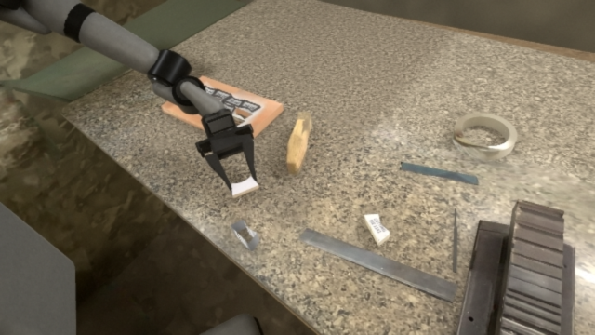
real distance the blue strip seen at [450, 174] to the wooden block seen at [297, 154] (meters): 0.273
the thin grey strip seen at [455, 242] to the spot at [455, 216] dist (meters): 0.048
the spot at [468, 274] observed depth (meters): 0.495
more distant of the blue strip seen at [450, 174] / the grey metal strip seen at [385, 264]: blue strip
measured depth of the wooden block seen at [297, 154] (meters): 0.653
